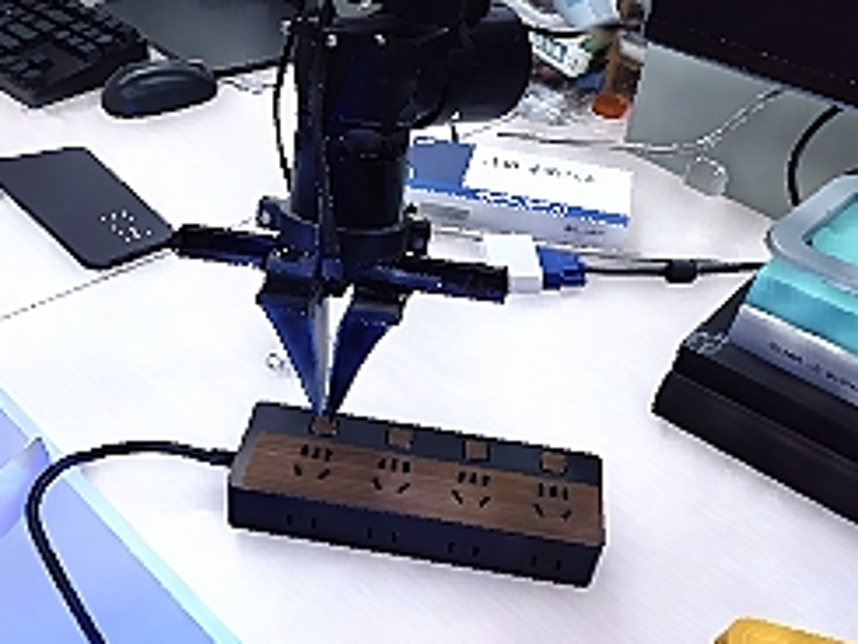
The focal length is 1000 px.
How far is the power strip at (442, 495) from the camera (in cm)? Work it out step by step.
True span ≈ 20.9 cm
Edge pixels: (210, 457), (605, 523)
Apparent span = √((605 - 210)² + (523 - 457)²) = 400 px
Distance from the camera = focal length · true span / apparent span = 1000 · 20.9 / 400 = 52.2 cm
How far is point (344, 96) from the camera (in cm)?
44.2
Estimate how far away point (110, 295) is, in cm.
67.8
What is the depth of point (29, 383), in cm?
60.4
